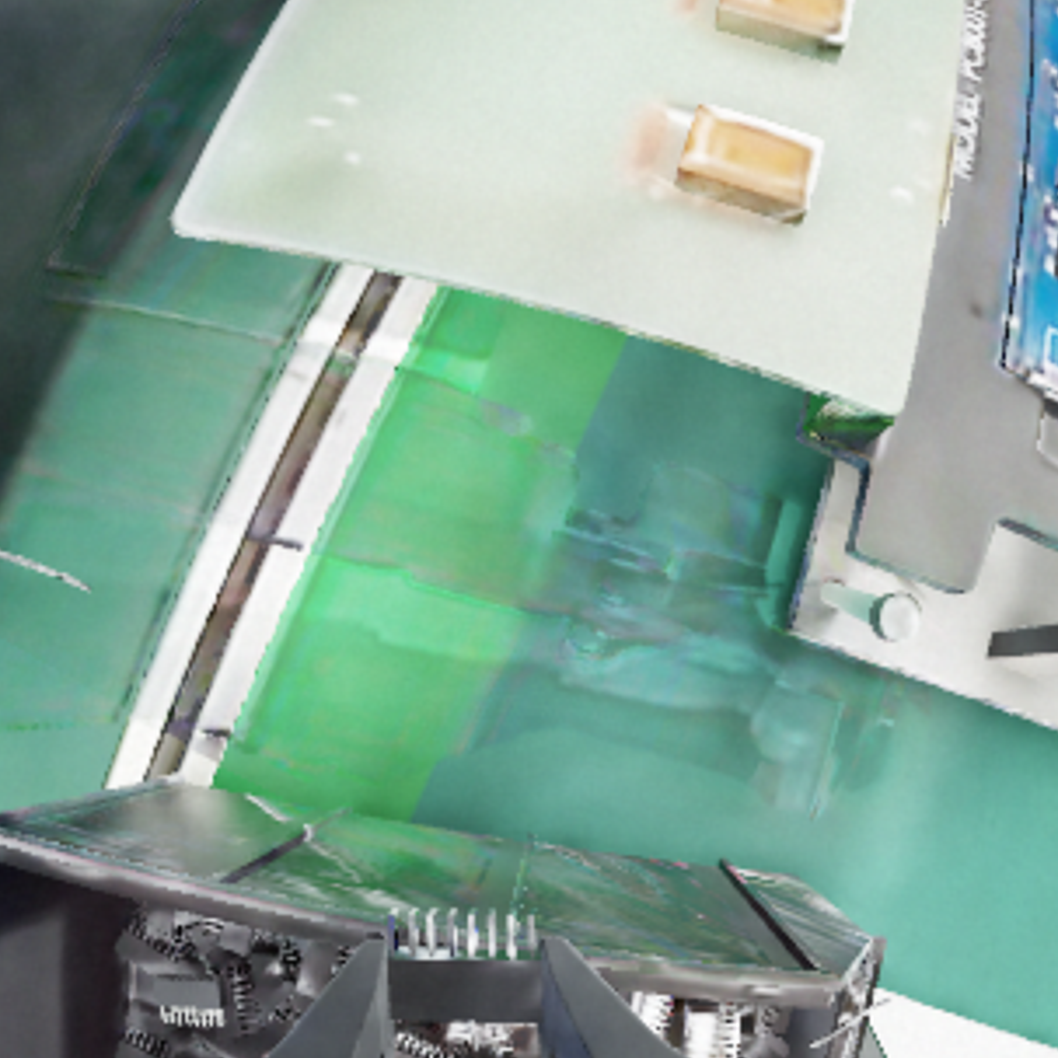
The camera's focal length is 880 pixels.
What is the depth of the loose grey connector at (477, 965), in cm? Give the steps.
Physical size: about 1.9 cm
Opposite edges: (388, 965), (541, 965)
Size in pixels = 541 - 388 = 153 px
Distance = focal length * physical size / size in pixels = 880 * 1.9 / 153 = 10.9 cm
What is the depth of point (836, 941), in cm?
18.9
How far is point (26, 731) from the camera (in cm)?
30.4
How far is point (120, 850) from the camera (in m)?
0.183
